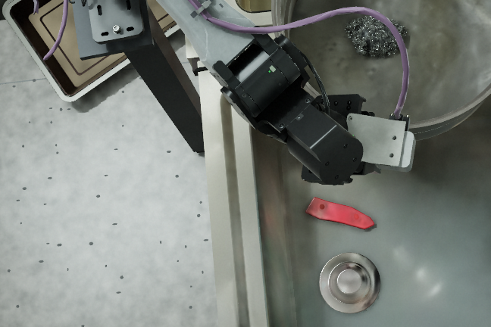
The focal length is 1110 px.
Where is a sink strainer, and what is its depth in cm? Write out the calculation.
Position in the image: (359, 284)
Edges: (319, 282), (380, 282)
Size in the image = 380 − 319 = 61 px
Actual size ≈ 8.6 cm
Depth = focal length × actual size / size in the image = 1110 × 8.6 / 61 = 156.5 cm
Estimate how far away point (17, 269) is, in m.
2.411
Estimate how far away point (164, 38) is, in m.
1.837
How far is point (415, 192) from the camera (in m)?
1.586
